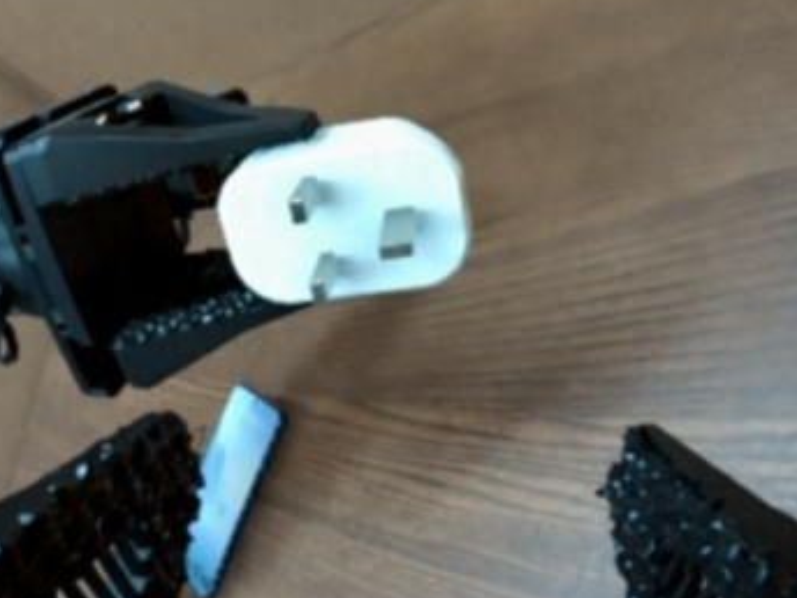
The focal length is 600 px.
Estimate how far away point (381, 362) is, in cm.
36.4
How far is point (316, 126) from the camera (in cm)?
16.9
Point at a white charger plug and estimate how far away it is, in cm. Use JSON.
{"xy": [399, 193], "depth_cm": 15.7}
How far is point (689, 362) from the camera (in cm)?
24.5
